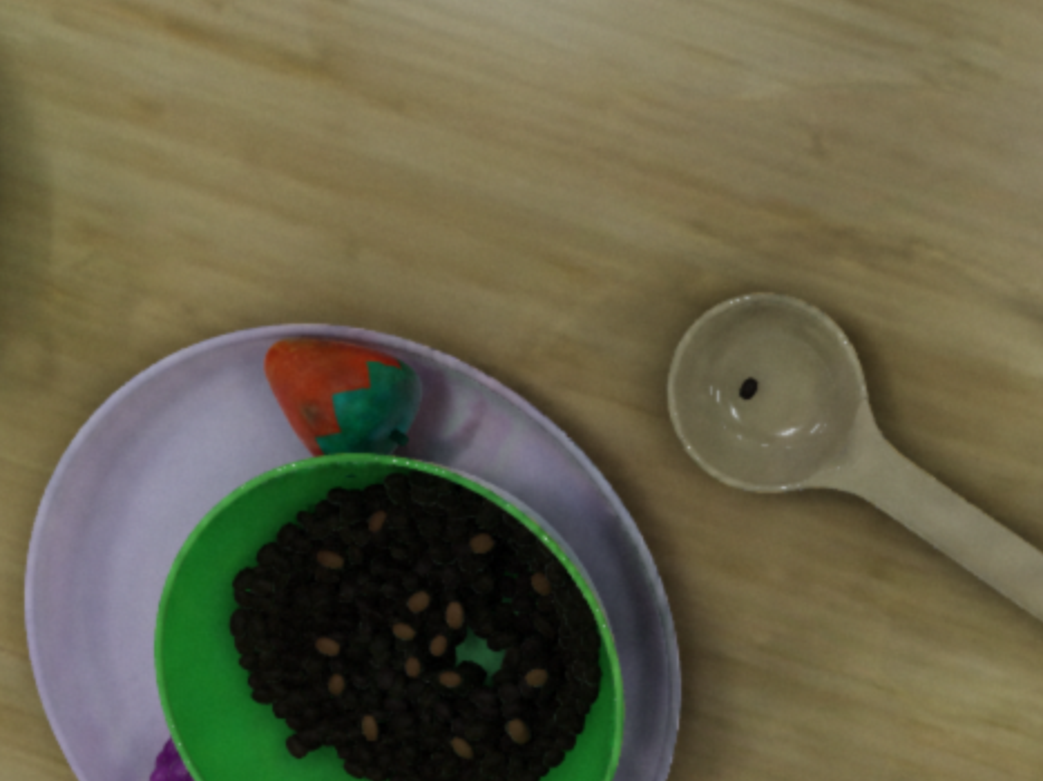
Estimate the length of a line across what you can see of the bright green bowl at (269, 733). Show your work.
Actual size ≈ 15.5 cm
Opposite edges: (156, 680), (622, 680)
Size in the image = 622 - 156 = 466 px
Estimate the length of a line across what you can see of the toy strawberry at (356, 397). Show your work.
Actual size ≈ 4.8 cm
Opposite edges: (274, 397), (421, 397)
Size in the image = 421 - 274 = 147 px
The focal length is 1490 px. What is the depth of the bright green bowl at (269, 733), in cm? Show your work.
Depth = focal length * actual size / size in the image = 1490 * 15.5 / 466 = 49.6 cm
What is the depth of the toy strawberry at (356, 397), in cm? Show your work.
Depth = focal length * actual size / size in the image = 1490 * 4.8 / 147 = 48.7 cm
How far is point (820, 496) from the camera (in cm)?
51.3
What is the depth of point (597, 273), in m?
0.500
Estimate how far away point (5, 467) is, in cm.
55.6
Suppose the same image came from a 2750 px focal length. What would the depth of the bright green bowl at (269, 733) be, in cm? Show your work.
Depth = focal length * actual size / size in the image = 2750 * 15.5 / 466 = 91.5 cm
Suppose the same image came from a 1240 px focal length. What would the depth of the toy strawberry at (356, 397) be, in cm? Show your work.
Depth = focal length * actual size / size in the image = 1240 * 4.8 / 147 = 40.5 cm
